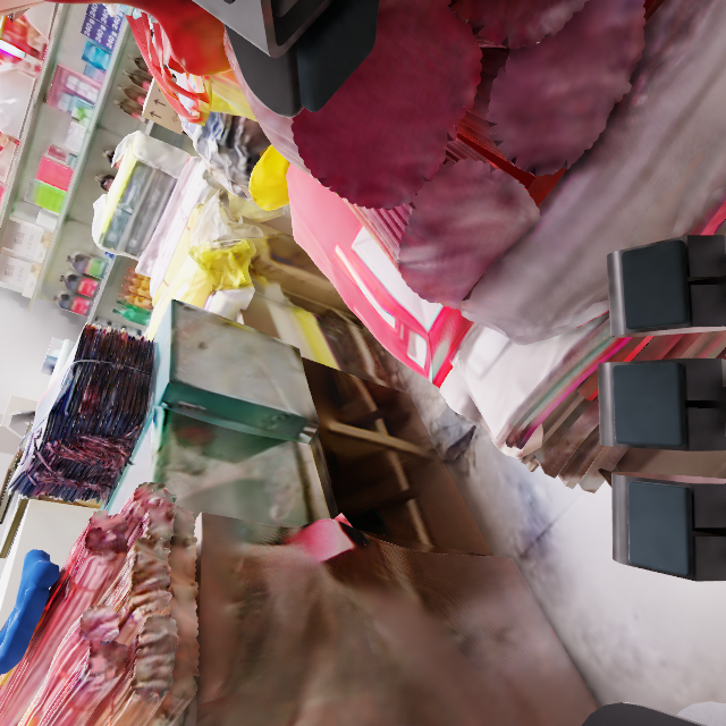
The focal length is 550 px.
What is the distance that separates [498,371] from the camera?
0.287 m

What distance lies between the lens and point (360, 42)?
10.7cm

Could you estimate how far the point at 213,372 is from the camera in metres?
1.151

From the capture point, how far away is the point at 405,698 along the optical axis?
73.7 cm

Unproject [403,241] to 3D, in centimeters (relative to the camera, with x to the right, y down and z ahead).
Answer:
(1.8, -5.3, 24.0)

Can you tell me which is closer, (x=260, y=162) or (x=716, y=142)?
(x=716, y=142)

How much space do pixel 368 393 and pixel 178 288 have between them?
70.3 cm

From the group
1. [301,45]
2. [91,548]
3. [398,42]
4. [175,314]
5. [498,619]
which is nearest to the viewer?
[301,45]

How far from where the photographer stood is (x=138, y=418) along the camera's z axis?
3.695ft

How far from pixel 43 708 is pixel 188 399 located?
56.4 centimetres

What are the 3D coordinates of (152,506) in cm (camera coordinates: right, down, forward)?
(-28.7, 19.6, 74.9)

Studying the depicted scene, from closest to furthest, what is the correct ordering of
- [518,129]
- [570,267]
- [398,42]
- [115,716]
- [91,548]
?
1. [398,42]
2. [518,129]
3. [570,267]
4. [115,716]
5. [91,548]

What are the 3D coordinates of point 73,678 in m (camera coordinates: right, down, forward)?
(-0.315, 0.343, 0.595)

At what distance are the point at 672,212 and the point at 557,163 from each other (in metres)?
0.054

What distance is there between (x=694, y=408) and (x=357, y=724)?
69.1 cm

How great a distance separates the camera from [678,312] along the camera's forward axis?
0.143 metres

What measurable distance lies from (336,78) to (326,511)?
103.8 cm

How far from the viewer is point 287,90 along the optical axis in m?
0.106

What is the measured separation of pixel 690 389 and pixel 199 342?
1.163 m

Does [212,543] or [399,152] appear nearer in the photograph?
[399,152]

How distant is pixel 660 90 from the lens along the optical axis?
236 millimetres

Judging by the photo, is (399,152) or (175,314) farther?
(175,314)

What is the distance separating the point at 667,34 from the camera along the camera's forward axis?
237mm
